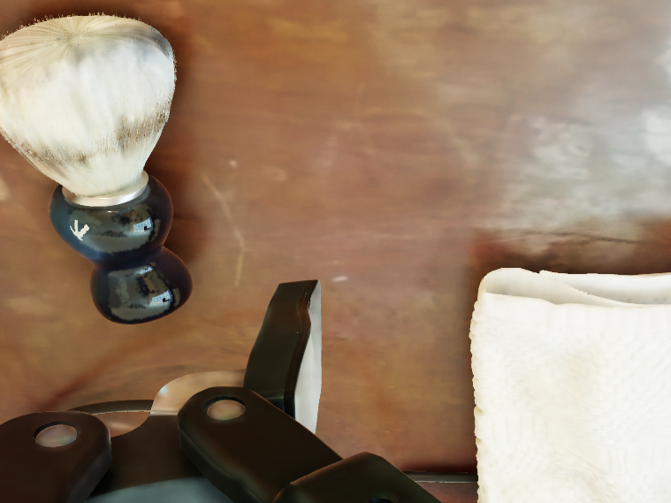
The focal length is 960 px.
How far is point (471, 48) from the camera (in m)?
0.315
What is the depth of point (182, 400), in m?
0.127
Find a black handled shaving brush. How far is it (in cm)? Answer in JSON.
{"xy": [76, 118], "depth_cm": 28.1}
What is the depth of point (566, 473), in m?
0.401
